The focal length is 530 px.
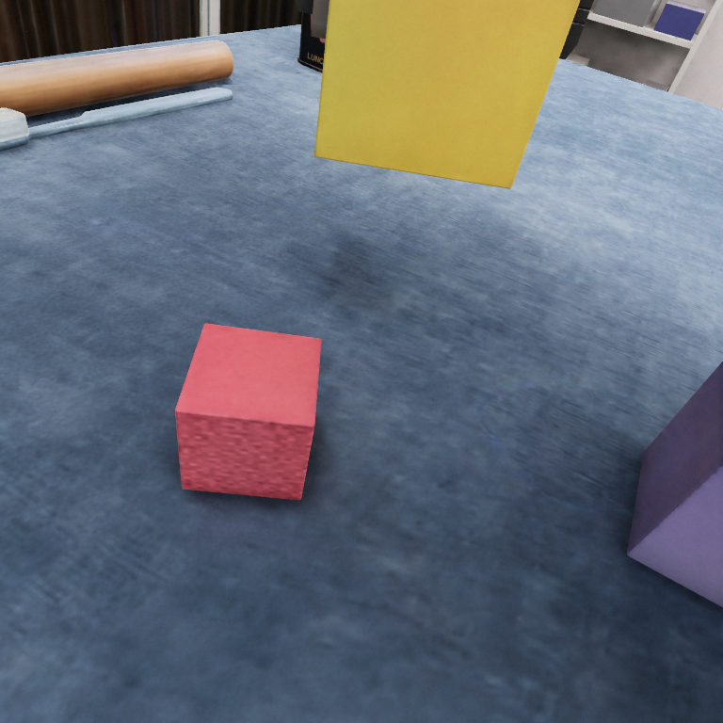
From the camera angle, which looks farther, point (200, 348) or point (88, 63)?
point (88, 63)

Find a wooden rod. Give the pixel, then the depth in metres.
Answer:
(116, 82), 0.337 metres

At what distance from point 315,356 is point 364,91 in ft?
0.277

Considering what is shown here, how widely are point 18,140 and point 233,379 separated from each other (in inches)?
9.29

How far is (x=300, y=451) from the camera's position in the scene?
0.466 ft

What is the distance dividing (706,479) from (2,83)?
0.366 metres

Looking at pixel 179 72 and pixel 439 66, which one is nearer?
pixel 439 66

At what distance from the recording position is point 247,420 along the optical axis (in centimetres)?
13.4

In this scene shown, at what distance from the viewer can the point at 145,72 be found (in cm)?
35.1

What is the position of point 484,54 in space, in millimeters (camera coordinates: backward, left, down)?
(-158, -36, -91)

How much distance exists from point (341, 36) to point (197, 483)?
136 mm

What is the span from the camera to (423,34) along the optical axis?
15.5 centimetres

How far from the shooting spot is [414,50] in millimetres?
157

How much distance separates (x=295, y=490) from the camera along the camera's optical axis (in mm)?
154

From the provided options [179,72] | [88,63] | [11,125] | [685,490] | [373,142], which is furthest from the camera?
[179,72]

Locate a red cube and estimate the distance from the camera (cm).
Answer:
[224, 423], 13.4 cm

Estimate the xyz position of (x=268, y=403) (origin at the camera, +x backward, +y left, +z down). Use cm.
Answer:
(-13.8, 2.4, 1.1)

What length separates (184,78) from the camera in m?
0.379

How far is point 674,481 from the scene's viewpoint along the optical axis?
6.17 inches
